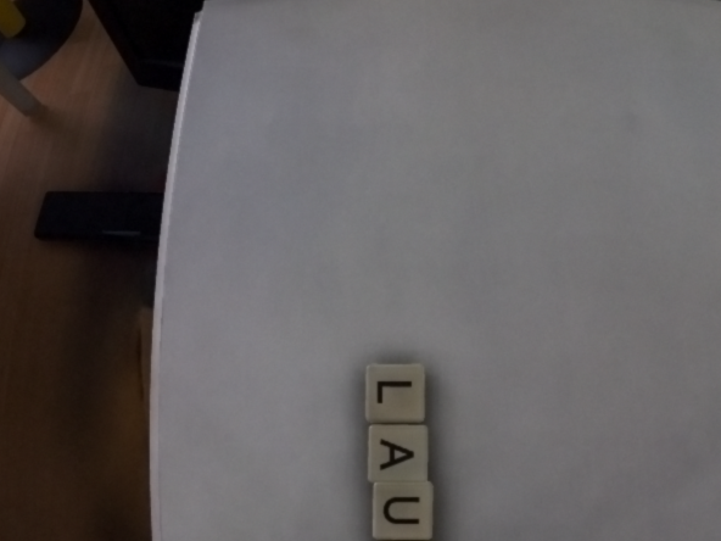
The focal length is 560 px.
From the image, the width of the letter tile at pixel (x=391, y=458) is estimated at 1.9 cm.
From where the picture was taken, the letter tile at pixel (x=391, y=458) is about 17.1 cm away.
